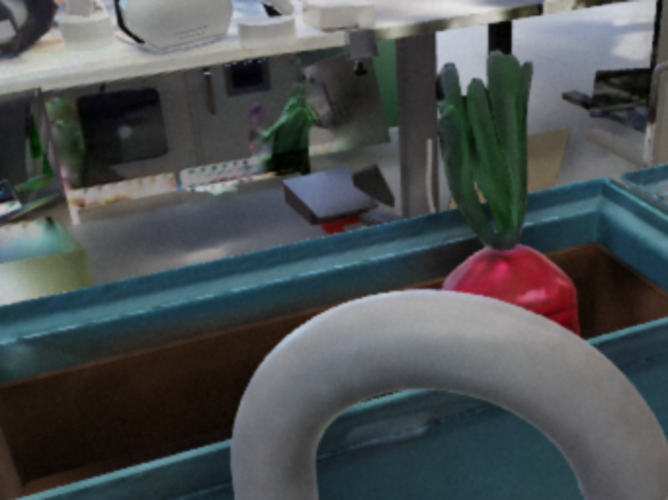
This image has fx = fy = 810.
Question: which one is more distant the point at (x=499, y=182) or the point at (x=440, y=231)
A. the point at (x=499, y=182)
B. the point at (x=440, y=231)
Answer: B

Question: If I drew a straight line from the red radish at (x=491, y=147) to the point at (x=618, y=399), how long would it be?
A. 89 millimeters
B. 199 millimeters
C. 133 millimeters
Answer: C

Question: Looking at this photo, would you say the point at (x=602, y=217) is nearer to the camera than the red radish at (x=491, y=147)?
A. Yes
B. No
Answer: B

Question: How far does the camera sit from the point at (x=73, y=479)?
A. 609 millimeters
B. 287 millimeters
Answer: B

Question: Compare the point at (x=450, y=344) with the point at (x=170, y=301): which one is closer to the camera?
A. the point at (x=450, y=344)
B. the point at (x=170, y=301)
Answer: A

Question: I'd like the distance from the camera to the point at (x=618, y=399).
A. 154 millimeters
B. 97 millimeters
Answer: A

